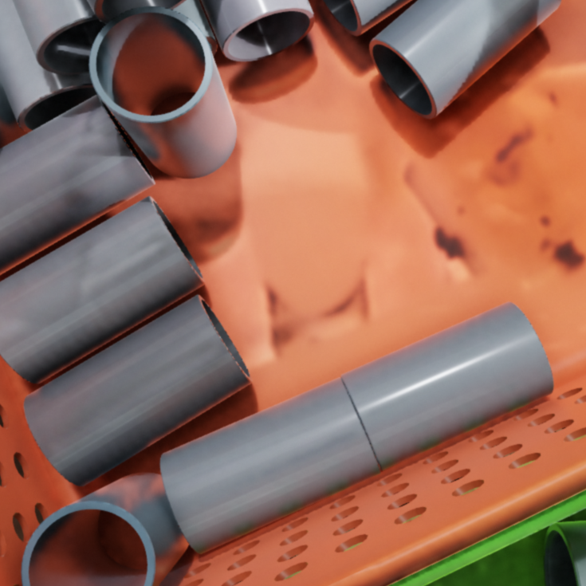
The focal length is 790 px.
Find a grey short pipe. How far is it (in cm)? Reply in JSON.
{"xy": [198, 143], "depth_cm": 22.2}
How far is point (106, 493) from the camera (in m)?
0.198
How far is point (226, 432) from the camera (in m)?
0.223
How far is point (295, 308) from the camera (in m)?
0.250
